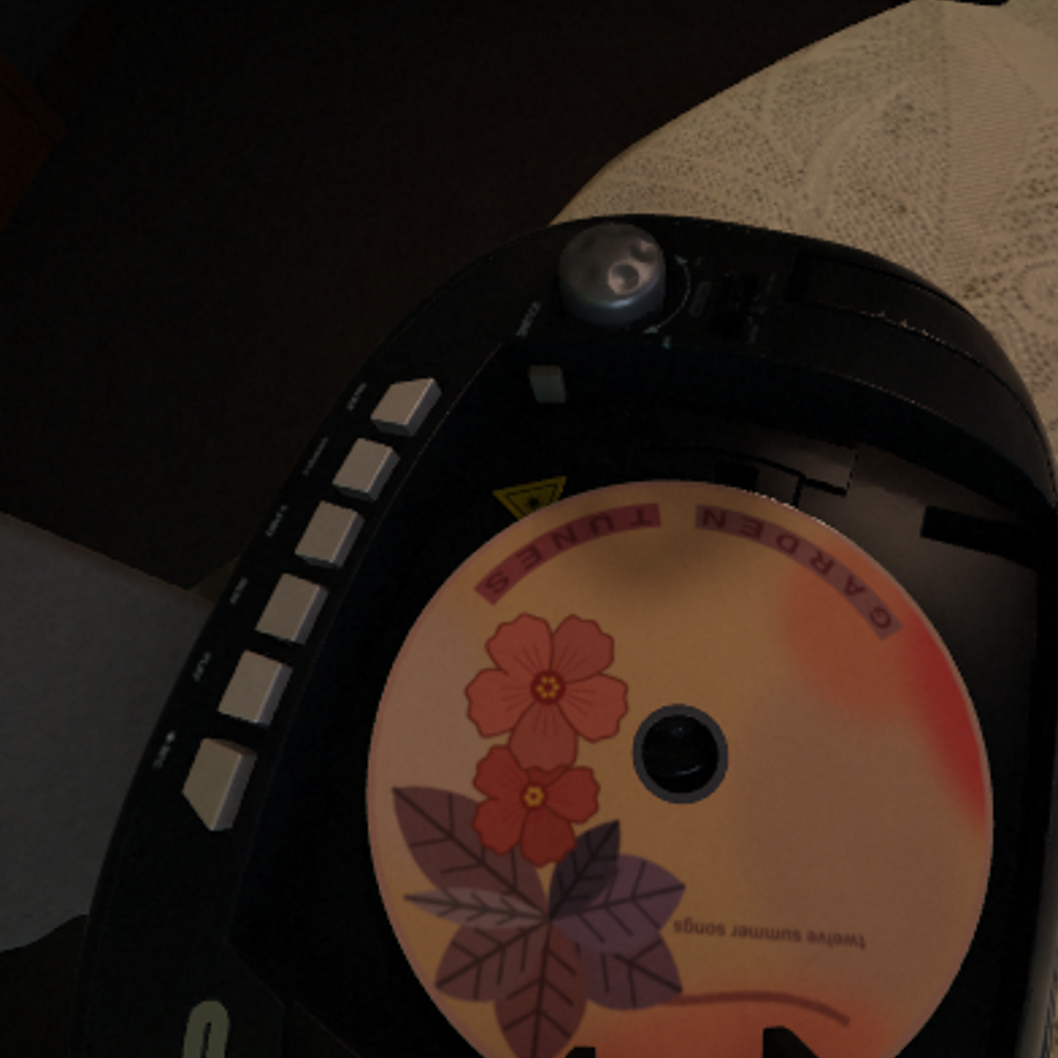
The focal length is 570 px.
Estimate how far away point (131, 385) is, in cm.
140.7
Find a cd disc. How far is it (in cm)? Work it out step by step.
Location: (869, 745)
Edges: (392, 929), (964, 684)
Size in pixels = sqrt((964 - 392)^2 + (929 - 684)^2) = 622 px
Actual size: about 11.8 cm
Distance = focal length * actual size / size in pixels = 570 * 11.8 / 622 = 10.8 cm
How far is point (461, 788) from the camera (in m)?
0.109
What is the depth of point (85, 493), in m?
1.317
